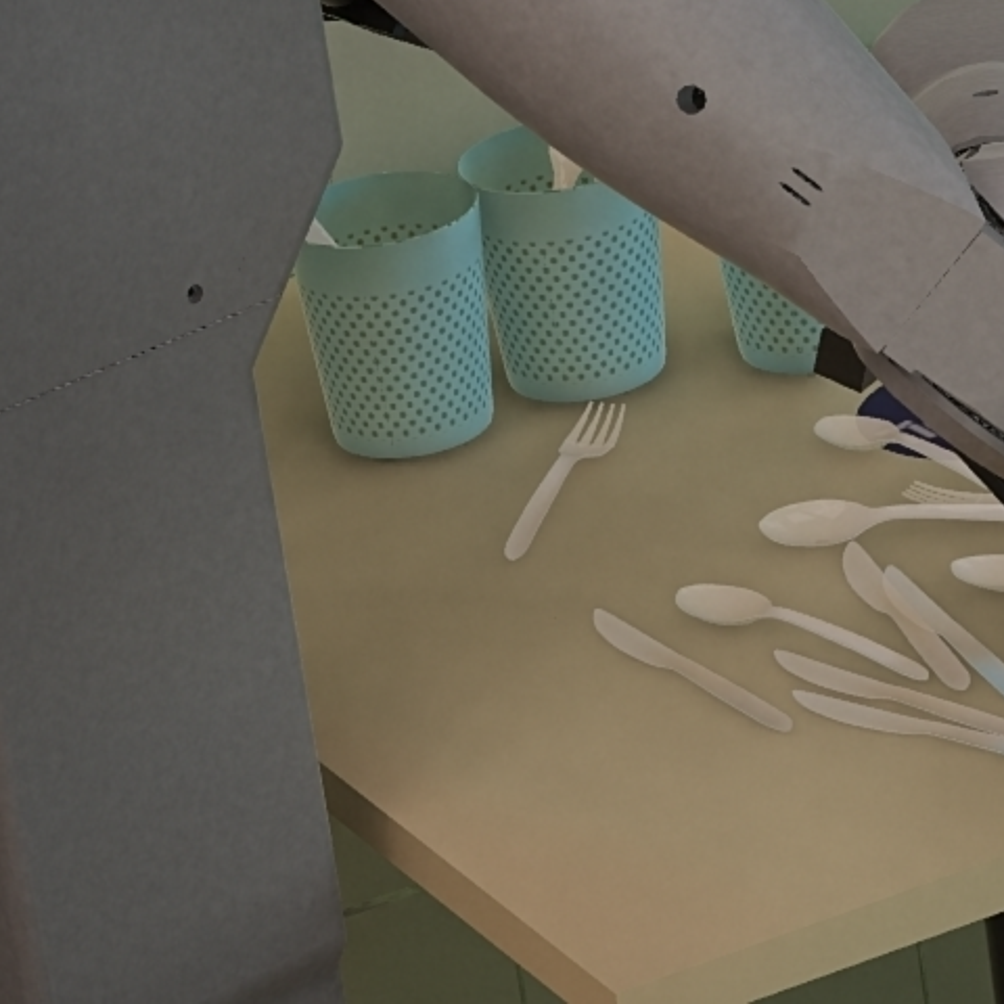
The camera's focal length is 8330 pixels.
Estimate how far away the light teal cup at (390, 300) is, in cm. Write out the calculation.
True size: about 13.7 cm
Opposite edges: (381, 173), (402, 457)
Size in the image = sqrt((402 - 381)^2 + (457 - 173)^2) = 285 px
Distance = focal length * true size / size in the image = 8330 * 13.7 / 285 = 400.4 cm
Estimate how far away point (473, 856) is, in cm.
343.9
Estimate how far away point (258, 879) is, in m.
3.435
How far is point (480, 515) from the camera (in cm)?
376.6
